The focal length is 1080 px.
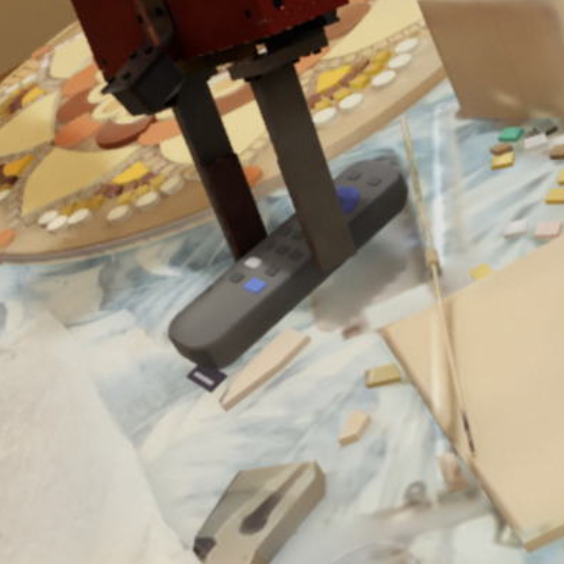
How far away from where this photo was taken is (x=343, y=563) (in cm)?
36.7

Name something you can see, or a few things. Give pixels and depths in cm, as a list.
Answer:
- black remote control (236, 327): 49.0 cm
- flat beige board (547, 367): 40.4 cm

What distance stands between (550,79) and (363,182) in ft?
0.345

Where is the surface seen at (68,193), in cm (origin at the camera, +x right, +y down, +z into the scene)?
(-13.9, -5.8, 70.5)

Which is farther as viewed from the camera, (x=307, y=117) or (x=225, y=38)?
(x=307, y=117)

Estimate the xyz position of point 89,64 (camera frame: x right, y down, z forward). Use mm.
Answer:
(-161, -183, 904)

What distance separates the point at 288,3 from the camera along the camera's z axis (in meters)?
0.417

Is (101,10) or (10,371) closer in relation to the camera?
(101,10)

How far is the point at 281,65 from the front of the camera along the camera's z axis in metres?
0.440

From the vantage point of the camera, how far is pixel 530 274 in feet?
1.475

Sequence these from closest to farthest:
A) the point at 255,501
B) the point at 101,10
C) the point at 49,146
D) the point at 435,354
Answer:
the point at 255,501, the point at 435,354, the point at 101,10, the point at 49,146

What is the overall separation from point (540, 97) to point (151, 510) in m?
0.280

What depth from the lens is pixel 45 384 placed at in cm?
55.8

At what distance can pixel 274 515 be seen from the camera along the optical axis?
0.401 metres

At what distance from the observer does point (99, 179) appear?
704mm

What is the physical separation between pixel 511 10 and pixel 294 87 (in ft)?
0.404

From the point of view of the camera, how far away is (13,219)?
2.344 ft

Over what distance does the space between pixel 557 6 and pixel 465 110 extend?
0.319 feet
